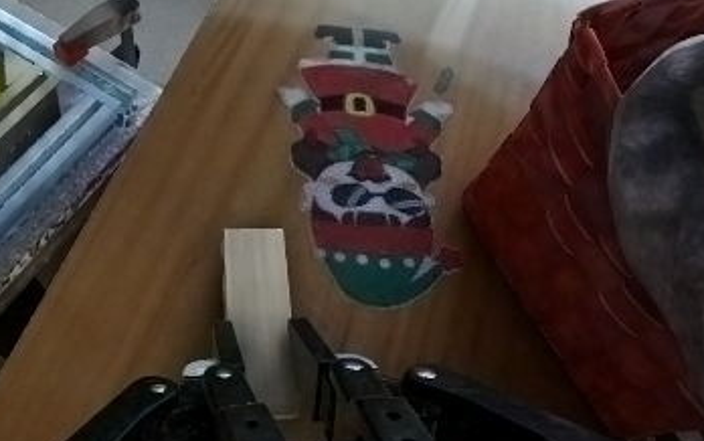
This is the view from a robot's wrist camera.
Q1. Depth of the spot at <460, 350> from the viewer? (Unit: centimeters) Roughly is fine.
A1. roughly 21 cm

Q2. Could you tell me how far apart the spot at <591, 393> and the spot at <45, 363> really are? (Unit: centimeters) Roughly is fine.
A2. roughly 22 cm

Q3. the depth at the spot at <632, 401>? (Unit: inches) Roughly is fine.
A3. roughly 8 in

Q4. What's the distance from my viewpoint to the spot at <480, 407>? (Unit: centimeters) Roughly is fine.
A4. roughly 12 cm

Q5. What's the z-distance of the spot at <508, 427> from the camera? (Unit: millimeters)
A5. roughly 112 mm

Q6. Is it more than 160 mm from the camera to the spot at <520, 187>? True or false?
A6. true

